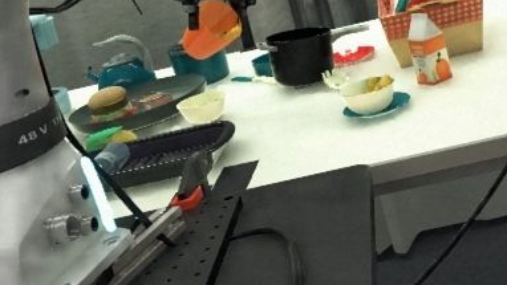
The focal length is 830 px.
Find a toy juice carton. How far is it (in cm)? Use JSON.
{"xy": [430, 37], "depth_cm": 123.2}
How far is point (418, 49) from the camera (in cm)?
124.1
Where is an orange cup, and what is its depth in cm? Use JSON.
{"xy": [201, 48], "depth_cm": 129.4}
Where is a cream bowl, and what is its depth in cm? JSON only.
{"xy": [206, 106], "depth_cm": 131.3}
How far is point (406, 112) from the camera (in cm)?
114.9
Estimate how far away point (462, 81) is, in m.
1.229
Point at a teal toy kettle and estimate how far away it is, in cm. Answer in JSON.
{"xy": [145, 70], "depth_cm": 165.5}
